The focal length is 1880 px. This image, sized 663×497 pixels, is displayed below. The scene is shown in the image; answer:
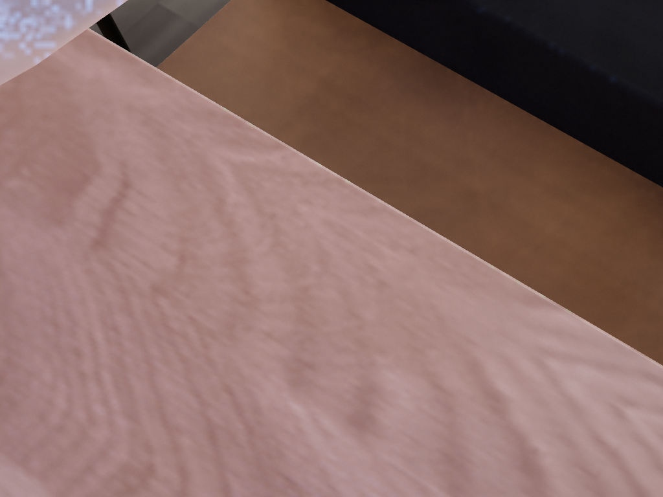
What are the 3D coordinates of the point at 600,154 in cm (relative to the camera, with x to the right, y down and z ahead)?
(20.7, -7.2, 144.3)

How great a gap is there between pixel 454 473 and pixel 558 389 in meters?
0.032

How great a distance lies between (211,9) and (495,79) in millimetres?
392

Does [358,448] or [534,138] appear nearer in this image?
[358,448]

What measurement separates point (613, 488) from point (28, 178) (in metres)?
0.159

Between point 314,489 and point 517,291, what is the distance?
69 millimetres

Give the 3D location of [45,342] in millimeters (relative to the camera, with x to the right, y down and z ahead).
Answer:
(-65, 21, 425)

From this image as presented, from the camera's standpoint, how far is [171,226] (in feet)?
1.457

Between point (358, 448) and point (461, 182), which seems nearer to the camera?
point (358, 448)

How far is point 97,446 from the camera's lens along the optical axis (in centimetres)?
40.9

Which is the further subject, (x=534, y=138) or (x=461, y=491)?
(x=534, y=138)

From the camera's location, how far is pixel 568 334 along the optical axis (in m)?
0.424

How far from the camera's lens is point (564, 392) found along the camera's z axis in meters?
0.415

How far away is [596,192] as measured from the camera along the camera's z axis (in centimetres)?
142.2

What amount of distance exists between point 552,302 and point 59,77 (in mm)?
138

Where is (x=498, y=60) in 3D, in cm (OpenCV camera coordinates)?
(12.9, -14.5, 144.5)

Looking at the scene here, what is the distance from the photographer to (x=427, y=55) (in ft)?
4.925

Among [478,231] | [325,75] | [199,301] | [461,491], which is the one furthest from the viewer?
[325,75]

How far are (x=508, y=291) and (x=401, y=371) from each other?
0.033 m

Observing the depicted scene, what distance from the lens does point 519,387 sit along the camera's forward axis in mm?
416

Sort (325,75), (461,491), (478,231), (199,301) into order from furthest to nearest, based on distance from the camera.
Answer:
1. (325,75)
2. (478,231)
3. (199,301)
4. (461,491)

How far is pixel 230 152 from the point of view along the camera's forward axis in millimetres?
458

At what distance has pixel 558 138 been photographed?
145.4 centimetres
